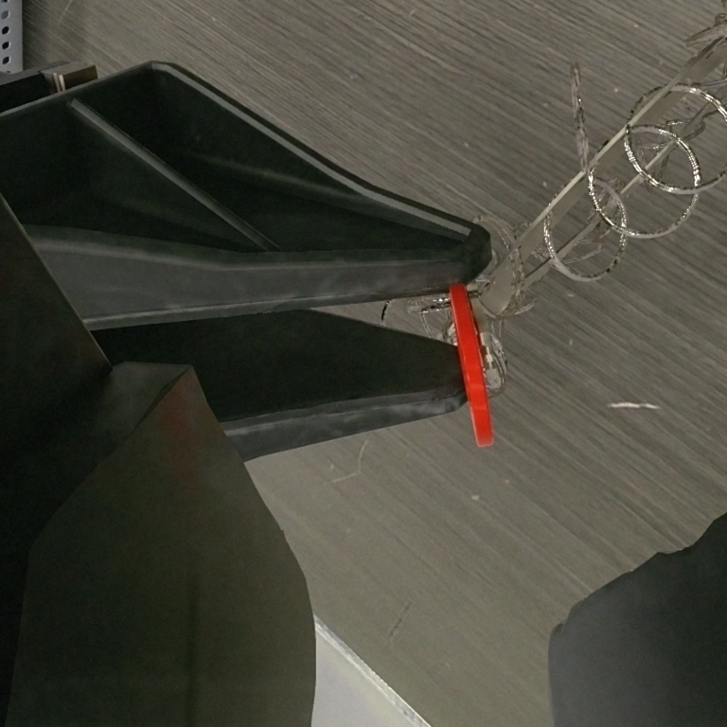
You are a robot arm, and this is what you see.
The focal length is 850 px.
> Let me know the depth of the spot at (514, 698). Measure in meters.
0.543
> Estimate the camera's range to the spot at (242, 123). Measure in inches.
6.3
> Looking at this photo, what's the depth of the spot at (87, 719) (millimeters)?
20
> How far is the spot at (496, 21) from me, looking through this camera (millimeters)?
375
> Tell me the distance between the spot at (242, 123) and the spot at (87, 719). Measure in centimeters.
15.0
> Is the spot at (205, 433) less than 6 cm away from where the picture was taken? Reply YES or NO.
YES.
